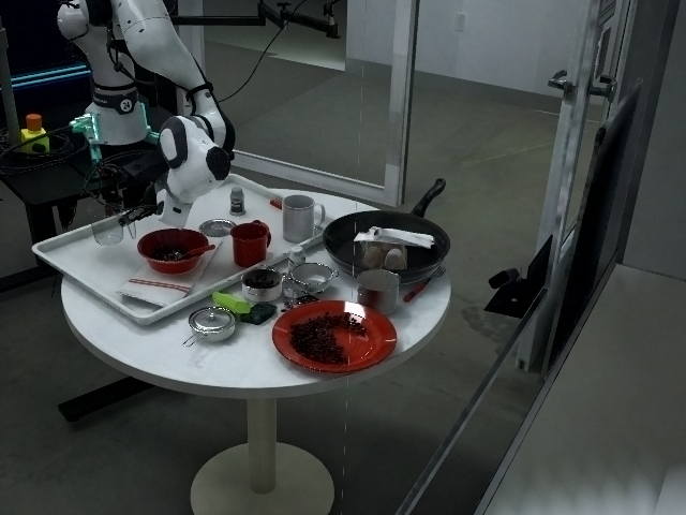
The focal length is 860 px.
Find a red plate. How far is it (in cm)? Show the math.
Pixel: (377, 351)
Opposite edges: (272, 336), (397, 336)
Apparent size = 397 - 272 = 125 px
Physical size: about 25.9 cm
Distance = focal length * physical size / apparent size = 860 * 25.9 / 125 = 178.2 cm
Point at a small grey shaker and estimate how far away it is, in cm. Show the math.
Pixel: (236, 211)
Opposite edges: (237, 186), (237, 216)
Apparent size = 216 - 186 = 30 px
Physical size: about 8.0 cm
Distance = focal length * physical size / apparent size = 860 * 8.0 / 30 = 229.3 cm
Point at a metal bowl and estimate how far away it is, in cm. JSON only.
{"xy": [307, 279], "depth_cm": 200.2}
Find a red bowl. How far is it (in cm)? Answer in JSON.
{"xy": [167, 237], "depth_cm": 207.8}
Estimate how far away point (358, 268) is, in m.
1.97
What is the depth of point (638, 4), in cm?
301.4
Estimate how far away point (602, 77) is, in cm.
261.2
